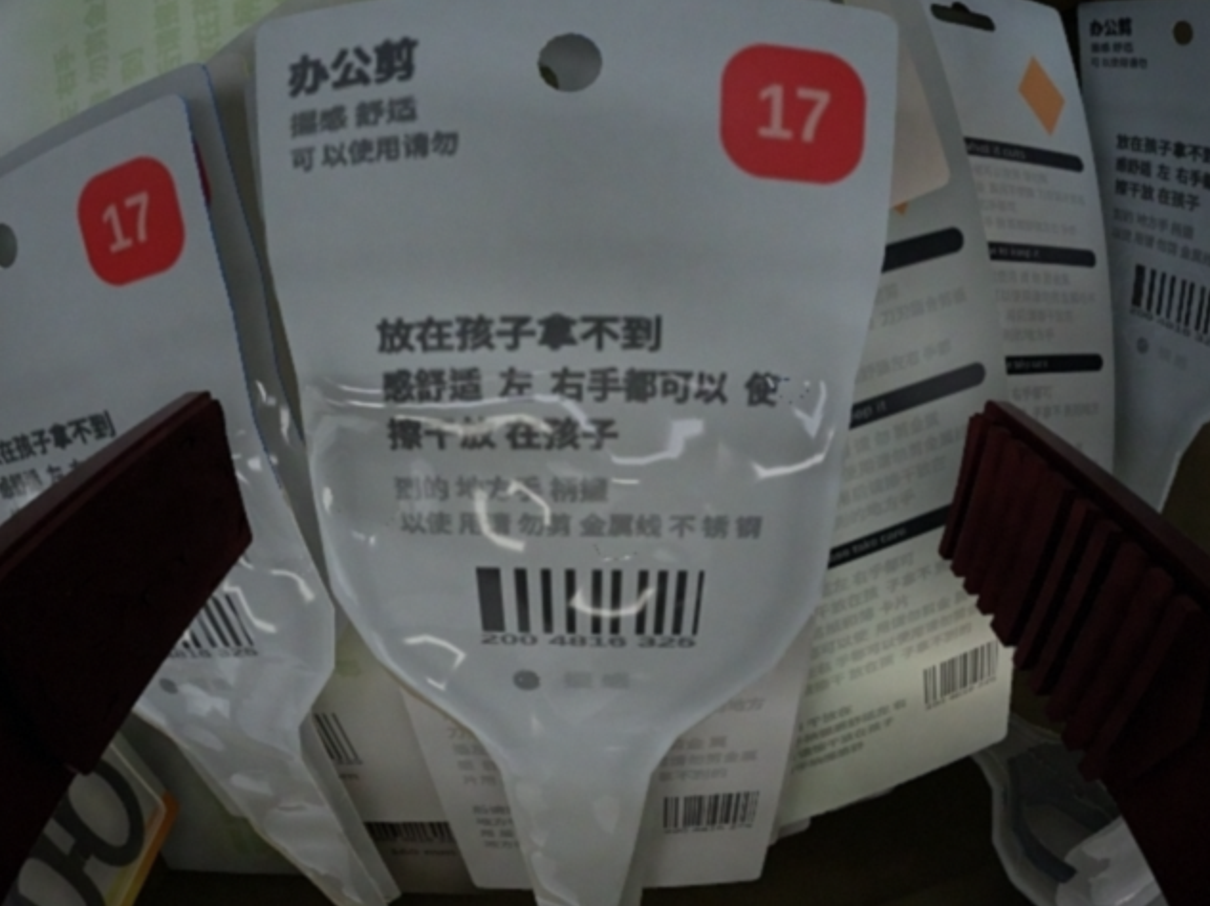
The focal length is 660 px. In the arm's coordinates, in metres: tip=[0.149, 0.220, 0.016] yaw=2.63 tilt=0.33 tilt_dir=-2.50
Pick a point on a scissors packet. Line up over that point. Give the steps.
Scissors packet: at (1197, 215)
Going straight down, the gripper lands at: (583, 455)
Gap right in the image ≈ 0.170 m
Gap up in the image ≈ 0.069 m
Image right, in the arm's axes = (cos(yaw), sin(yaw)) = (cos(2.63), sin(2.63)) = (-0.872, 0.490)
Image up, in the arm's axes = (-sin(yaw), cos(yaw)) = (-0.490, -0.872)
Move = gap right * image right + gap up * image up = 0.170 * (-0.872, 0.490) + 0.069 * (-0.490, -0.872) = (-0.182, 0.023) m
Goal = tip + move = (0.149, 0.220) + (-0.182, 0.023) = (-0.033, 0.243) m
Distance to move = sqrt((-0.182)^2 + 0.023^2) = 0.183 m
Lined up before the move (within 0.02 m)? 0.183 >= 0.02, so no
